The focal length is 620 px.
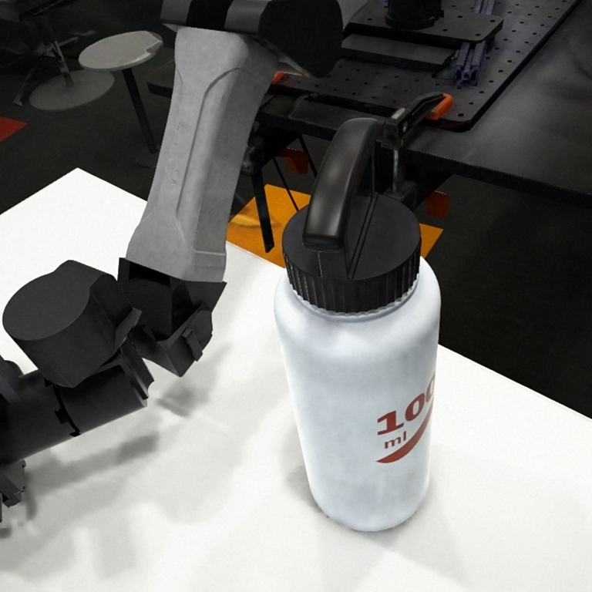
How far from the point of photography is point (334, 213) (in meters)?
0.251

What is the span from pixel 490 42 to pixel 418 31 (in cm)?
8.9

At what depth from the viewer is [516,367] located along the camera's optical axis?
4.584 feet

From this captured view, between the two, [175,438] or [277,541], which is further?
[175,438]

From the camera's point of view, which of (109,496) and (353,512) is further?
(109,496)

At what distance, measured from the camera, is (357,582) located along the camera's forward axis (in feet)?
1.367

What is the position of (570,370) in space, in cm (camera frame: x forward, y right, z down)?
(137.3, 61.0, 16.5)

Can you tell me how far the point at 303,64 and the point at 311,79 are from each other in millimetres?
260

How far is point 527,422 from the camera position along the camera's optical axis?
19.12 inches

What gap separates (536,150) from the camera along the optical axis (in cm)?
59.0

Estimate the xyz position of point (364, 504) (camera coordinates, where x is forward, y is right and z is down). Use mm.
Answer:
(410, 46, 138)

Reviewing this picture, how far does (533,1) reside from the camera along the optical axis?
0.802 metres

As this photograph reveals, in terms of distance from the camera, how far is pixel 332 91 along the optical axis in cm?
70.3

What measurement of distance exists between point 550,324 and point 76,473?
4.101ft

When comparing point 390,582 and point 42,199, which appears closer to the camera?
point 390,582

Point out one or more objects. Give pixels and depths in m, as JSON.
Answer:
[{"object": "black bottle lid", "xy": [334, 257], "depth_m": 0.271}, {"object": "white water bottle", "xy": [347, 407], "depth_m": 0.333}]

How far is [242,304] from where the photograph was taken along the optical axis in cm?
61.7

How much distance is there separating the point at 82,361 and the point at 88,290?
0.045 metres
